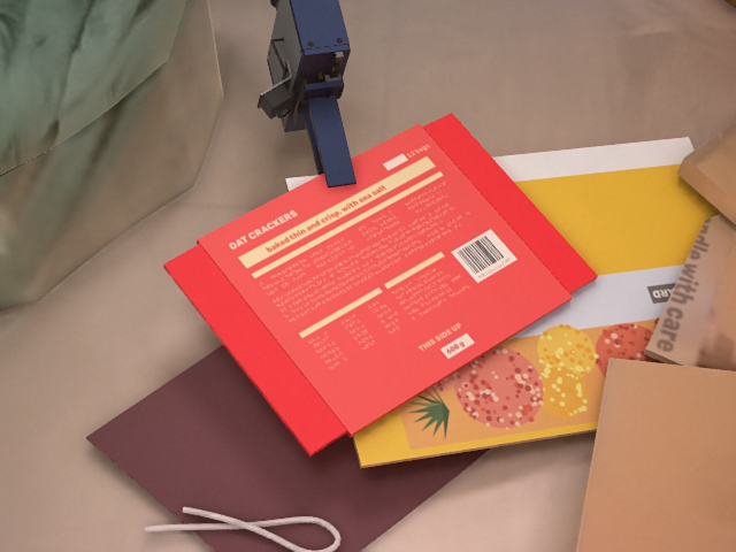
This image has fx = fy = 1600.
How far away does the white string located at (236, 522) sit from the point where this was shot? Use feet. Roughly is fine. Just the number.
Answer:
4
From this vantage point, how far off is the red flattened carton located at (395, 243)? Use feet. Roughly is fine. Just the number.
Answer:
5
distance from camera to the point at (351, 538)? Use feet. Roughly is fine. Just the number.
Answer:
4
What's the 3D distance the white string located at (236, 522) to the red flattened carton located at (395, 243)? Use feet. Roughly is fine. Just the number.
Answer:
1
